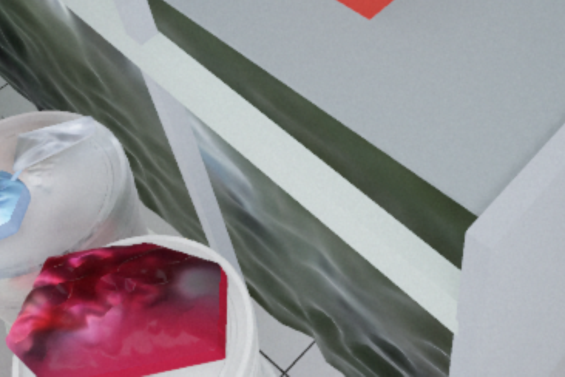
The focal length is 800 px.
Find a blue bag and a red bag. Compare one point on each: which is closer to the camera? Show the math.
Blue bag: pixel (0, 221), depth: about 118.7 cm
Red bag: pixel (71, 329), depth: about 105.0 cm
Comparison: 105.0 < 118.7
Closer to the camera: red bag
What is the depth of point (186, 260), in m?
1.109
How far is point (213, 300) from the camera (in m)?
1.073
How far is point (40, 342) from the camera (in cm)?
104.4
